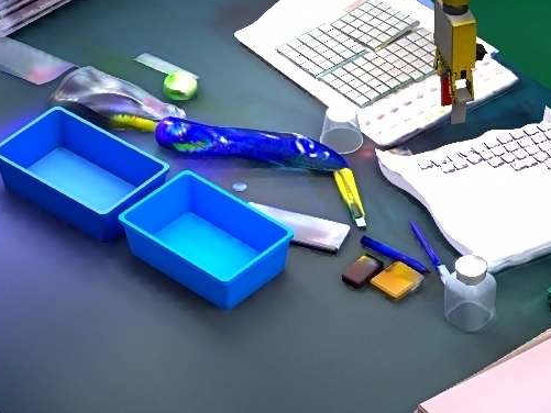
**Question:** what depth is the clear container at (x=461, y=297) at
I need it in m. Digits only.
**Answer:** 3.9

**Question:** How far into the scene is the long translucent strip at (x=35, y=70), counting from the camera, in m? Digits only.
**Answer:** 4.5

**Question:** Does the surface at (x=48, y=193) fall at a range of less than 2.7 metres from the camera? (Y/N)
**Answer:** N

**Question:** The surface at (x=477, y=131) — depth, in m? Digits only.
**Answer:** 4.3

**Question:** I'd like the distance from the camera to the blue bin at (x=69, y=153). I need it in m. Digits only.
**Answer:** 4.3

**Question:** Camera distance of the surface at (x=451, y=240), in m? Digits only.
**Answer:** 4.1

